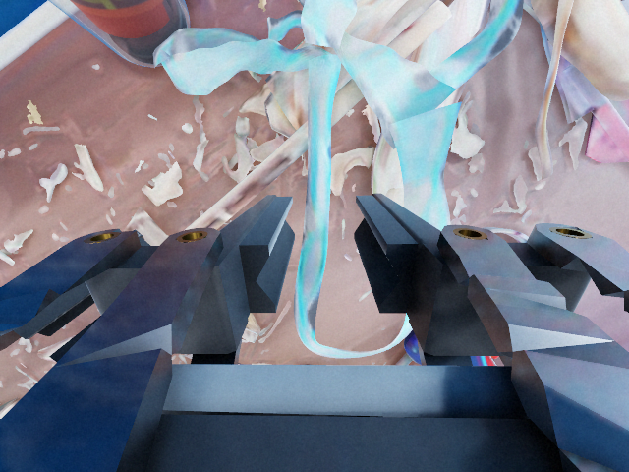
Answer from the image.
[request] Need the closer of the off-white scrap @ column 95, row 183 and the thin pale stick @ column 261, row 179 to the camera.
[reply] the thin pale stick
[request] What's the length of the vector from the spot at column 384, row 177 to the light blue ribbon @ column 387, row 89?
[reply] approx. 2.9 in
[request] Find the depth of the spot at column 595, row 248.
[reply] approx. 1.6 in
[request] Distance of the light blue ribbon @ column 387, row 89 from camera < 2 in?
[reply] no
[request] distance from the spot at column 321, row 60 to the thin pale stick @ column 261, row 179?
[reply] approx. 2.5 in
[request] Can you see whether the spot at column 223, row 432 or the spot at column 321, row 60 is farther from the camera?
[reply] the spot at column 321, row 60
[request] Could you estimate how much farther the spot at column 141, row 229 is from the camera than the spot at column 103, row 344?
[reply] approx. 6.3 in
[request] Can you tell how far the spot at column 384, row 177 is from the camera?
[reply] approx. 6.7 in
